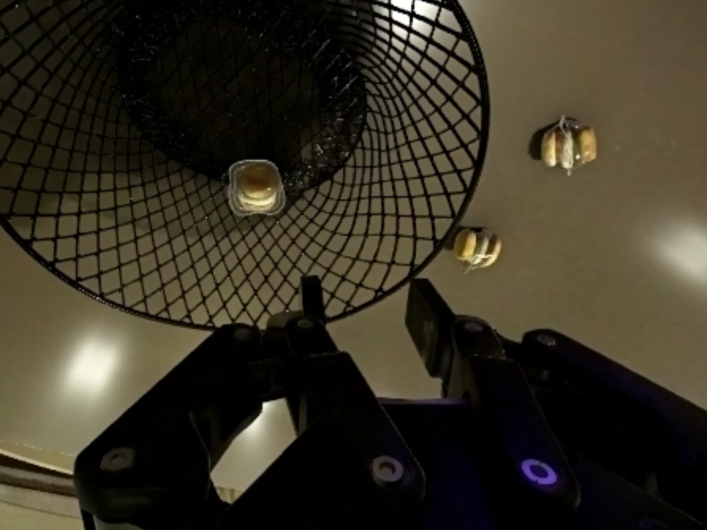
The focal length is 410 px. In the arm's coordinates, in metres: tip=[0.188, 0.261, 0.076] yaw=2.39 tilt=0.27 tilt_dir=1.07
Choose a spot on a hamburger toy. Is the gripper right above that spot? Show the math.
Hamburger toy: at (245, 187)
Going straight down, the gripper lands at: (321, 167)
Error right in the picture ≈ -0.050 m
Error up in the picture ≈ 0.001 m
Picture right, in the arm's axes = (cos(yaw), sin(yaw)) = (cos(2.39), sin(2.39)) = (-0.731, 0.683)
Picture up, in the arm's axes = (-sin(yaw), cos(yaw)) = (-0.683, -0.731)
Move = error right × picture right + error up × picture up = -0.050 × (-0.731, 0.683) + 0.001 × (-0.683, -0.731) = (0.036, -0.035) m
Goal = tip + move = (0.188, 0.261) + (0.036, -0.035) = (0.224, 0.226) m
Distance to move = √(0.036² + (-0.035)²) = 0.050 m
Lined up (within 0.02 m)? 0.050 ≥ 0.02, so no
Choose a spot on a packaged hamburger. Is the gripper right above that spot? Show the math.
Packaged hamburger: at (489, 244)
Going straight down, the gripper lands at: (321, 167)
Error right in the picture ≈ 0.124 m
Error up in the picture ≈ -0.050 m
Picture right, in the arm's axes = (cos(yaw), sin(yaw)) = (cos(2.39), sin(2.39)) = (-0.731, 0.683)
Picture up, in the arm's axes = (-sin(yaw), cos(yaw)) = (-0.683, -0.731)
Move = error right × picture right + error up × picture up = 0.124 × (-0.731, 0.683) + (-0.050) × (-0.683, -0.731) = (-0.056, 0.121) m
Goal = tip + move = (0.188, 0.261) + (-0.056, 0.121) = (0.132, 0.382) m
Distance to move = √((-0.056)² + 0.121²) = 0.133 m
Lined up (within 0.02 m)? 0.133 ≥ 0.02, so no
